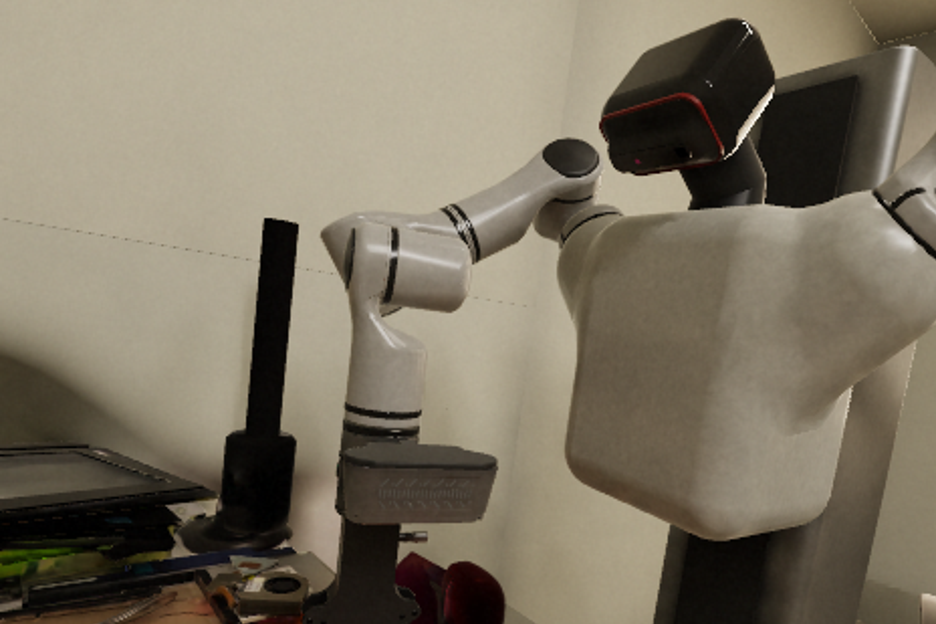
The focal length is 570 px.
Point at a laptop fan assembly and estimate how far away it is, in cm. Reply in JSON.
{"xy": [271, 588], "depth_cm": 64.4}
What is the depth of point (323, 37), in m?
0.968
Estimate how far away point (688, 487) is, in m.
0.447
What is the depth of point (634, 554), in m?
1.918
